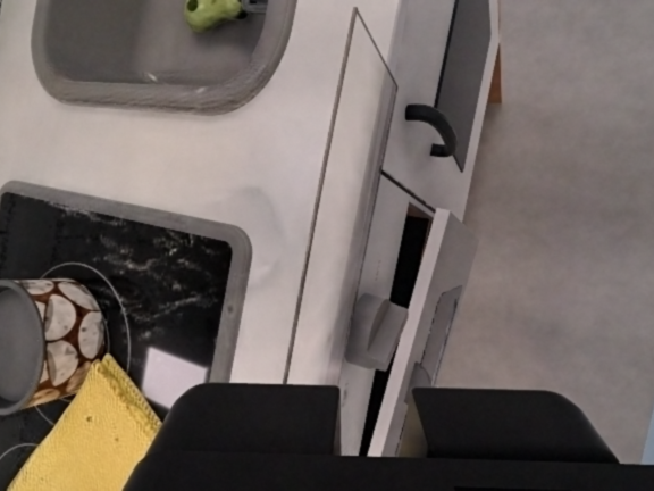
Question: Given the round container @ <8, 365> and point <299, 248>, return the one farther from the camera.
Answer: The round container @ <8, 365>

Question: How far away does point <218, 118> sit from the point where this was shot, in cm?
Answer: 20.0 centimeters

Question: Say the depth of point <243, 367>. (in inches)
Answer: 7.4 inches

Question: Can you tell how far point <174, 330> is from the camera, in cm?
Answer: 19.9 centimeters

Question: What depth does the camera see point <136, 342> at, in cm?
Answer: 20.9 centimeters

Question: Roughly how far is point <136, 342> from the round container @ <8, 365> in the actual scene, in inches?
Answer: 2.5 inches

